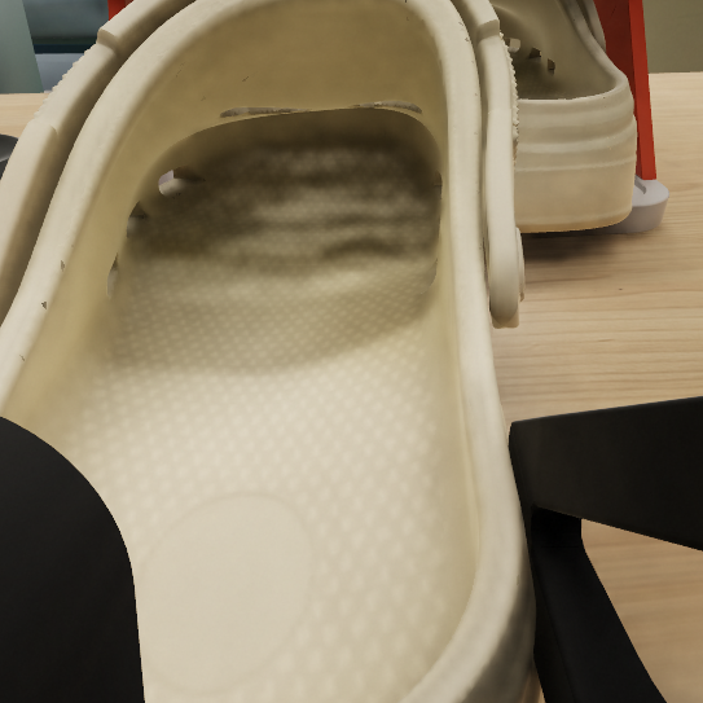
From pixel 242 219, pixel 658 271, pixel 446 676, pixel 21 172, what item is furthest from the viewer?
pixel 658 271

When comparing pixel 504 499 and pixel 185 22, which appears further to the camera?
pixel 185 22

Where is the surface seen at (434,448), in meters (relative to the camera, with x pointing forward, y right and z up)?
(0.123, 0.013, -0.015)

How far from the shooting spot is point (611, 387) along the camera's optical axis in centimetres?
23.4

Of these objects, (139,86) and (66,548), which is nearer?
(66,548)

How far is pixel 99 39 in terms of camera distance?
14.3cm

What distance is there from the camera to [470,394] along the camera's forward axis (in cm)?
10.4

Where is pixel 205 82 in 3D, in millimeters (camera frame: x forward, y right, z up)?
(163, -30, 56)

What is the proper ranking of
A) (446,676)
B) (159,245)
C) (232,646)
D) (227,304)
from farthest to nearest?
(159,245)
(227,304)
(232,646)
(446,676)

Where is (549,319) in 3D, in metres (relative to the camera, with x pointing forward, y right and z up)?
(0.272, 0.070, 0.011)

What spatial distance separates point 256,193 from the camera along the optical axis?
257 millimetres

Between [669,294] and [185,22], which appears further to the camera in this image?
[669,294]

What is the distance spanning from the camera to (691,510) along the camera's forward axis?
0.05 m

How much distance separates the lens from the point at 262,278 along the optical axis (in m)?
0.21

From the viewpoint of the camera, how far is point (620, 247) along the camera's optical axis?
1.062 feet

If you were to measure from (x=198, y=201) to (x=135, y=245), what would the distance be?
40 mm

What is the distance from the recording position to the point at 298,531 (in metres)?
0.12

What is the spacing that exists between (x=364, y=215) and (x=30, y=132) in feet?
0.43

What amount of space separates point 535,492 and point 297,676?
36mm

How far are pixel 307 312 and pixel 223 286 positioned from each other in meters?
0.03

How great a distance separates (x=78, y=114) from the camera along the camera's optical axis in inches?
5.55

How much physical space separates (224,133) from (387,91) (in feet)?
0.30

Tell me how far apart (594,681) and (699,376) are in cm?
18.8
